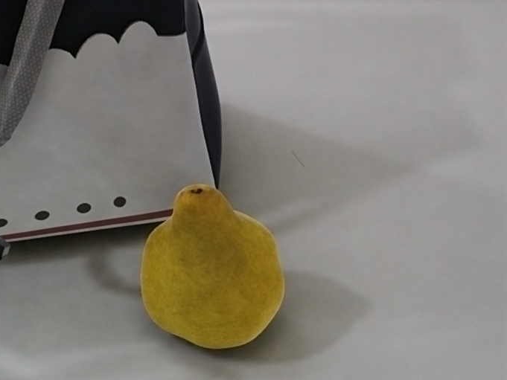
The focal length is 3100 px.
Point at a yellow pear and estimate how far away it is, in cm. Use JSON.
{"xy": [238, 284], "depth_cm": 151.4}
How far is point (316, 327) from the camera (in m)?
1.566
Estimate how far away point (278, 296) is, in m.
1.536
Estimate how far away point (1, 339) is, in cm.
156.4
